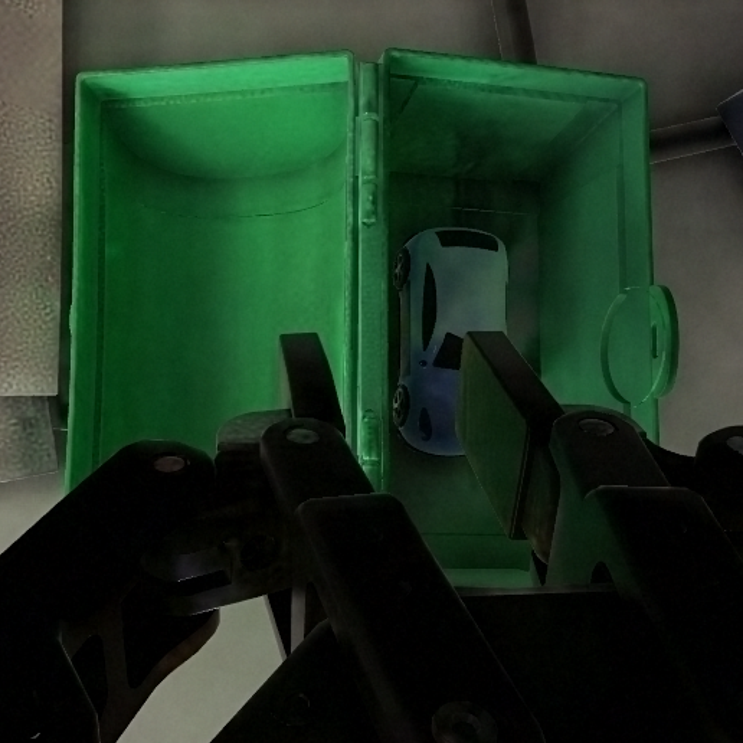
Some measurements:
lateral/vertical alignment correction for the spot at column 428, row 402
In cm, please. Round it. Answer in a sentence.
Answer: Correction is 3 centimetres to the right and 4 centimetres down.
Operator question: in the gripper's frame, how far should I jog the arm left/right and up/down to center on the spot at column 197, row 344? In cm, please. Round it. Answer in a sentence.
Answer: The in-plane displacement from the gripper axis to the spot at column 197, row 344 amounts to 4 centimetres to the left and 3 centimetres down.
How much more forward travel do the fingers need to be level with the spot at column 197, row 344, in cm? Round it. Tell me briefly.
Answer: 10 centimetres in the pointing direction.
